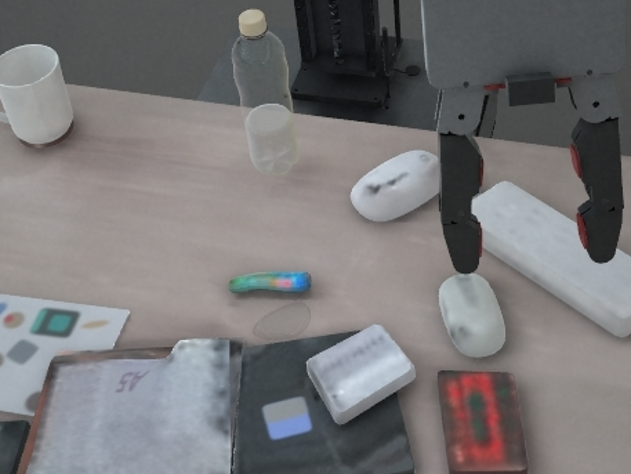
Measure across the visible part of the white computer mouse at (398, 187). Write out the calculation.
True span ≈ 6.9 cm
Edge pixels: (385, 161), (410, 211)
Apparent span = √((410 − 385)² + (211 − 161)²) = 56 px
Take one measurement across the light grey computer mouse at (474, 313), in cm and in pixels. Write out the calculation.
True span ≈ 5.8 cm
Edge pixels: (444, 324), (498, 306)
Apparent span = √((498 − 444)² + (324 − 306)²) = 57 px
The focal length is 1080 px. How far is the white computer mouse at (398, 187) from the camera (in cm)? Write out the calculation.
Depth = focal length × true span / apparent span = 1080 × 6.9 / 56 = 133.1 cm
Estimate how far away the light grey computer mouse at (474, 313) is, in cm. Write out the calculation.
Depth = focal length × true span / apparent span = 1080 × 5.8 / 57 = 109.9 cm
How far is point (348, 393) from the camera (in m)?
1.062
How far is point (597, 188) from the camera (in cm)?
100.7
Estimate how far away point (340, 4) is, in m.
1.874
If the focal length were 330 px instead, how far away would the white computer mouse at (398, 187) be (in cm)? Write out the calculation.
Depth = focal length × true span / apparent span = 330 × 6.9 / 56 = 40.7 cm
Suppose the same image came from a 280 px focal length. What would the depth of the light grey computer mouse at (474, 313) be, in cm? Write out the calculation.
Depth = focal length × true span / apparent span = 280 × 5.8 / 57 = 28.5 cm
